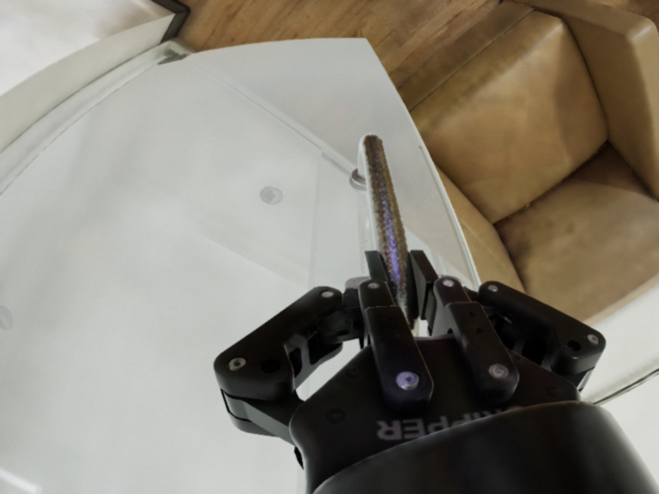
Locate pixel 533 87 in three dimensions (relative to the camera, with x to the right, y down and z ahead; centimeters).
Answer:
(53.5, -41.8, 63.4)

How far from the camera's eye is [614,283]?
0.67m

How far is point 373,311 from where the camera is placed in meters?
0.10

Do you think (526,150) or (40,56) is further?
(526,150)

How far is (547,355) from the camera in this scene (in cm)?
8.7

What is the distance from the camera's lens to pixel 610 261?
68.6cm

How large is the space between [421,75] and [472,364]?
1.10 m

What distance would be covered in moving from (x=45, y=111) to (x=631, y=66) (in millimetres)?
1251

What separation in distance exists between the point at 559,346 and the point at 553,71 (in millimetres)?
877

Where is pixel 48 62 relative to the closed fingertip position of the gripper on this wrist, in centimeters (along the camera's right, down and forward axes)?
(-57.1, -36.3, 18.5)

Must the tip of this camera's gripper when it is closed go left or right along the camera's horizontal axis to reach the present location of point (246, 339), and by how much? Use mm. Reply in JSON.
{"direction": "left", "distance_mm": 60}

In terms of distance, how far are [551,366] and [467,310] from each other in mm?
37

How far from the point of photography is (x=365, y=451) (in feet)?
0.19

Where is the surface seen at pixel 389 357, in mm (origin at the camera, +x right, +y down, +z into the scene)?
(16, 29, 78)

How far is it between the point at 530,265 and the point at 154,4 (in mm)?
1534

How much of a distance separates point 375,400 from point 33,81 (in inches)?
27.35

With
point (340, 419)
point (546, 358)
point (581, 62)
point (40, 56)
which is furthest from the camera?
point (581, 62)

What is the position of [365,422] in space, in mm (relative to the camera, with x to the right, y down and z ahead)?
(8, 41, 66)

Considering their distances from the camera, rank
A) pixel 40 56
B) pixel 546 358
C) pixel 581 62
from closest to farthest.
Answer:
pixel 546 358, pixel 40 56, pixel 581 62

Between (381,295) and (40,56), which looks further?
(40,56)

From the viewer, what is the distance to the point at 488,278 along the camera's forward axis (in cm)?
81.7

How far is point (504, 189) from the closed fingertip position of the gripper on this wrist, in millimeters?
899

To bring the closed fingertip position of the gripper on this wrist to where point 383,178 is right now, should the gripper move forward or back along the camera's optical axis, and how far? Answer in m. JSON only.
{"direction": "forward", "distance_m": 0.033}

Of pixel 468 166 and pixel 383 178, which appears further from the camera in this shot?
pixel 468 166

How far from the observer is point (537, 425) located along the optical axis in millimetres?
33

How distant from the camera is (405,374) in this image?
71 millimetres

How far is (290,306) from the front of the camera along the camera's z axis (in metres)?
0.11
